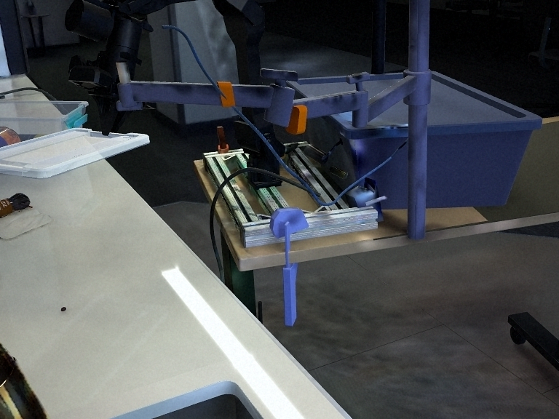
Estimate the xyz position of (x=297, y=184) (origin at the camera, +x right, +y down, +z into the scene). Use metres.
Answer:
(0.037, -0.052, 1.424)

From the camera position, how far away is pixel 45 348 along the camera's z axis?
0.904m

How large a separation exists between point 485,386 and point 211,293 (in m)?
1.433

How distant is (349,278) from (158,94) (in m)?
2.037

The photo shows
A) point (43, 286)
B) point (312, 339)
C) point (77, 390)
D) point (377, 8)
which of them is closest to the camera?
point (77, 390)

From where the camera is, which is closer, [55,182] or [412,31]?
[412,31]

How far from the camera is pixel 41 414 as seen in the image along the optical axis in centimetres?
39.1

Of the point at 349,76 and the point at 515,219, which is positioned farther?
the point at 515,219

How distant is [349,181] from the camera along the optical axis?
1.502 meters

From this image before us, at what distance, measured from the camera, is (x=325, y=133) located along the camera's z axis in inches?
62.36

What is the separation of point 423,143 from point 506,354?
1.314 m

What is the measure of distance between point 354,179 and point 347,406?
92.4cm

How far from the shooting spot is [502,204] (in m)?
1.464

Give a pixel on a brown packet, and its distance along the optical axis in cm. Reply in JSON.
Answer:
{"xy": [6, 204], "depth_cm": 132.5}

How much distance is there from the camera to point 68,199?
140.3 cm

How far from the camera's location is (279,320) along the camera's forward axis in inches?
100.92

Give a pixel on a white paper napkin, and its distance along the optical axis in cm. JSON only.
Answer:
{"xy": [17, 227], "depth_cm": 126.9}

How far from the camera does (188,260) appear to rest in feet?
3.715

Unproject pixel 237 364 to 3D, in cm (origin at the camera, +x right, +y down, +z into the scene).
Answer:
(-5.3, 19.4, 86.0)
